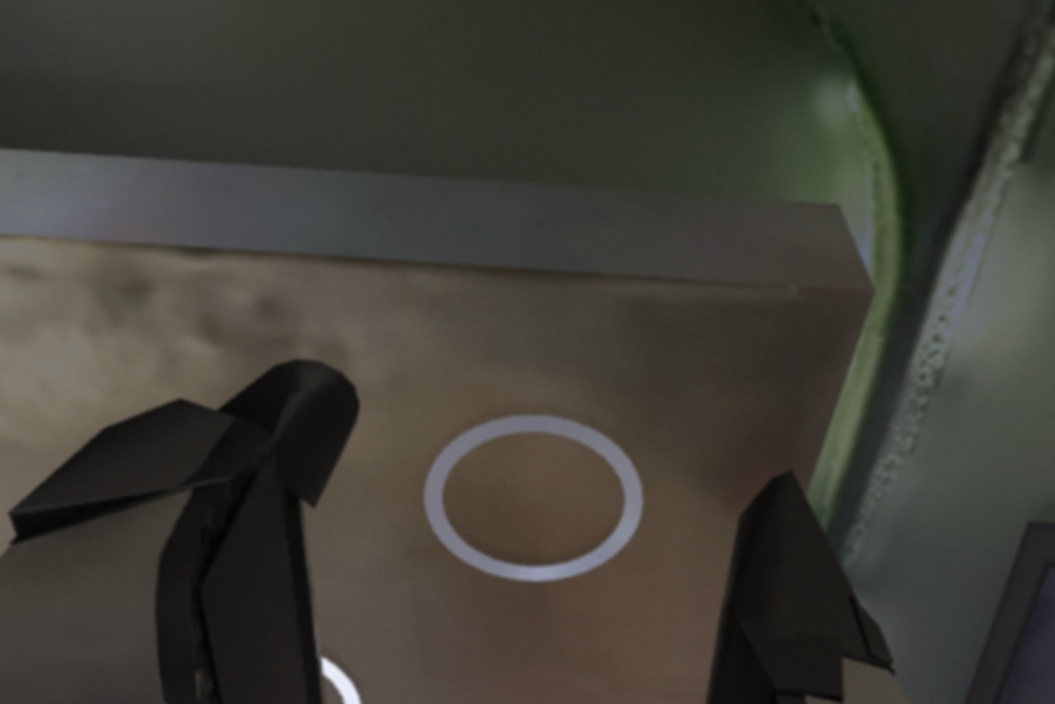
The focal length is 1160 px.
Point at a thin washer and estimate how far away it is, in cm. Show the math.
Position in the image: (445, 466)
Edges: (423, 498), (641, 498)
Span in pixels = 641 − 423 = 218 px
Physical span ≈ 2.6 cm
Depth = focal length × physical span / span in pixels = 1160 × 2.6 / 218 = 13.8 cm
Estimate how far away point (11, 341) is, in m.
0.130
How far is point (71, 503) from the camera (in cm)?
8.6
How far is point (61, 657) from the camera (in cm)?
8.2
